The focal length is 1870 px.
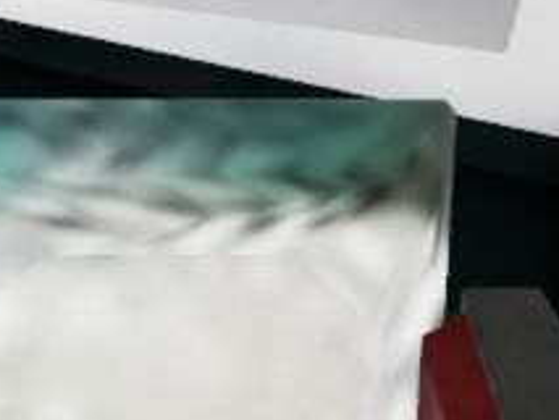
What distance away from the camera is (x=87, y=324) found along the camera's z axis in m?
0.106

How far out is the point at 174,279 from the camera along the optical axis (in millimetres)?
106

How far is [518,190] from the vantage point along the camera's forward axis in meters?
0.211

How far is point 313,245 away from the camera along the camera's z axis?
0.105m

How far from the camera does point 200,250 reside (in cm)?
10.5

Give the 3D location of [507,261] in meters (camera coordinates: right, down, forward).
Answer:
(0.024, 0.005, 0.203)

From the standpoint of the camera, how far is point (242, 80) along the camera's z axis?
20.4 cm

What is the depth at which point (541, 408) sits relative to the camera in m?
0.100

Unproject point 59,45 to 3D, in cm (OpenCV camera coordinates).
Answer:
(-2.4, -1.8, 20.2)

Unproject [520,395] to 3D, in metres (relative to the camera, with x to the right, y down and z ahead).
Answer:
(0.013, 0.010, 0.102)

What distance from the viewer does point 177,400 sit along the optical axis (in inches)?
4.28

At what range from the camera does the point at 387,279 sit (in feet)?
0.351
